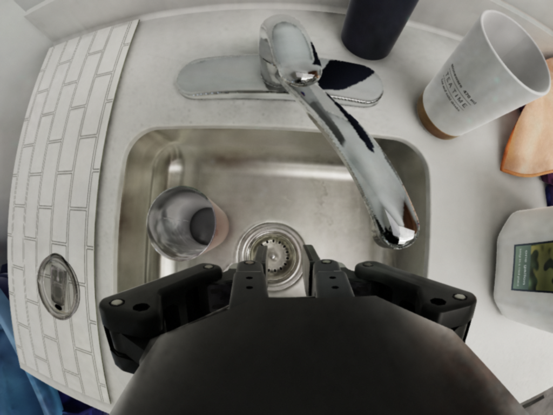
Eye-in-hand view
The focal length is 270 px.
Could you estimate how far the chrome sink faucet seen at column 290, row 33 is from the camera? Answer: 6.7 inches.
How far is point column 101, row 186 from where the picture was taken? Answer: 11.7 inches.
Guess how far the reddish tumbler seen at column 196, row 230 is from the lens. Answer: 17.0 inches.
